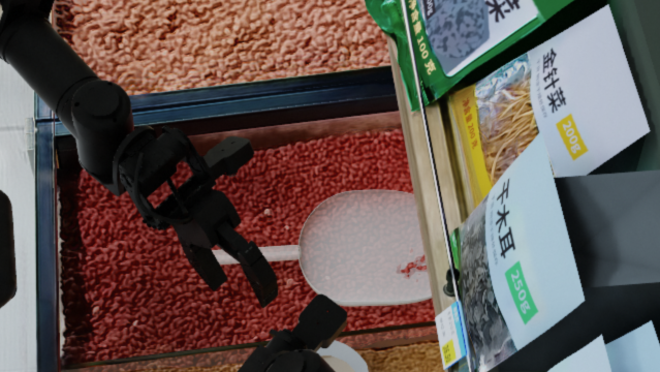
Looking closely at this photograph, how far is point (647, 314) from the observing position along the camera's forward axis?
1.84m

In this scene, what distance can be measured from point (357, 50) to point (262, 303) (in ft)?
2.28

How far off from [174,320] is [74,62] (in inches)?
17.63

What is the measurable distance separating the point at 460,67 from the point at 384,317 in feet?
1.59

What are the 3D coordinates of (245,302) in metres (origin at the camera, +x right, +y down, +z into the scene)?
(-0.123, 0.169, 2.509)

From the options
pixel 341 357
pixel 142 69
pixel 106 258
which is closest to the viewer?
pixel 341 357

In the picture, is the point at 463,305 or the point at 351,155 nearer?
the point at 463,305

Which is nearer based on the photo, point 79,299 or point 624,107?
point 624,107

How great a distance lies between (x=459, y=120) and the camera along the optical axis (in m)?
2.12

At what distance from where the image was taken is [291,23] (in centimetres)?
283.8

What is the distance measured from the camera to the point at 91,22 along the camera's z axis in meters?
2.81

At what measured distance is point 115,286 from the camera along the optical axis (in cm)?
251.2

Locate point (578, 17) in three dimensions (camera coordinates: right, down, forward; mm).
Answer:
(304, -206, 2109)

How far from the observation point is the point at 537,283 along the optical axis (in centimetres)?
178.8

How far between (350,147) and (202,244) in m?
0.47

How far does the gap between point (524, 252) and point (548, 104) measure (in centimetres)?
26.2

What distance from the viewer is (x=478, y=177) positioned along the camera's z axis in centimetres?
206.1

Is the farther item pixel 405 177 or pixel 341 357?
pixel 405 177

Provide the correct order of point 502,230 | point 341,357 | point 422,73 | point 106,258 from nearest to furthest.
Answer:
1. point 502,230
2. point 422,73
3. point 341,357
4. point 106,258

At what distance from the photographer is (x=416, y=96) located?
213.1 centimetres

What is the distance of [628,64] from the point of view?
2015mm

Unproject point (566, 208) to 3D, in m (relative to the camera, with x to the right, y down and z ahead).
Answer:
(0.255, 0.024, 1.863)

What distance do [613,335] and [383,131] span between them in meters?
0.84
